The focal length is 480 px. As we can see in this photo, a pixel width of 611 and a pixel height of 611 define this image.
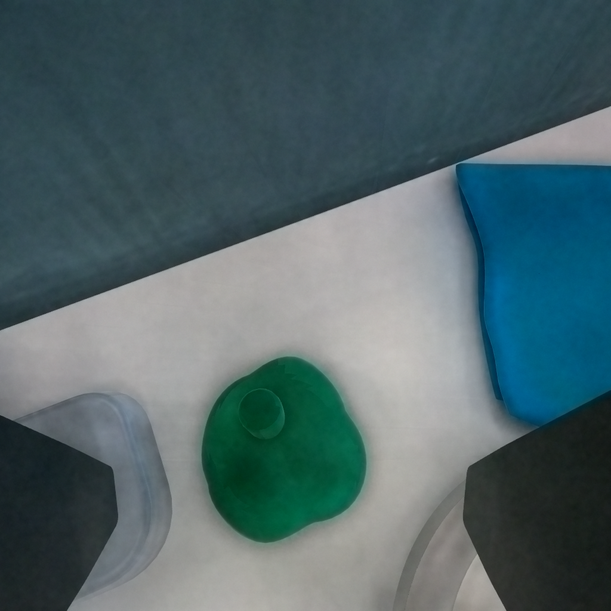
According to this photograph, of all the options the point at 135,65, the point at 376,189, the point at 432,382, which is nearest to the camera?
the point at 135,65

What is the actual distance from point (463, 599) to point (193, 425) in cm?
10.1

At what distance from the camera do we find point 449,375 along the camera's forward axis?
0.171 meters

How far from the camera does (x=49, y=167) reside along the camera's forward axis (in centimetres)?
13.6

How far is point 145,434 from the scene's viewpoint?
0.520 feet

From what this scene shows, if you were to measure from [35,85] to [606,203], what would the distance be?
0.625 feet

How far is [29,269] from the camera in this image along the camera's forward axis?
0.181 meters

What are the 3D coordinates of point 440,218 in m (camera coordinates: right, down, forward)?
(0.053, -0.034, 0.190)

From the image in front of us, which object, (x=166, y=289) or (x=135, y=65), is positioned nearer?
(x=135, y=65)

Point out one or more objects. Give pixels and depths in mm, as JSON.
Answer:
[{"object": "green pepper", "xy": [292, 479], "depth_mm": 133}]

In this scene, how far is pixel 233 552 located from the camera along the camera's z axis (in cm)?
15.3

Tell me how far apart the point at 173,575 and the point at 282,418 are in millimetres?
66

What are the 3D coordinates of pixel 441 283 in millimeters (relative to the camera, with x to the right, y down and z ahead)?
(51, -8, 182)

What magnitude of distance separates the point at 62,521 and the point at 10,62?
0.309 ft

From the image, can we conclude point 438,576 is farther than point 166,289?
No

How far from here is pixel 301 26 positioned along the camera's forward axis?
0.122m

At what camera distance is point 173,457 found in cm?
16.2

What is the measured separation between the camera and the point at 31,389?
0.169 meters
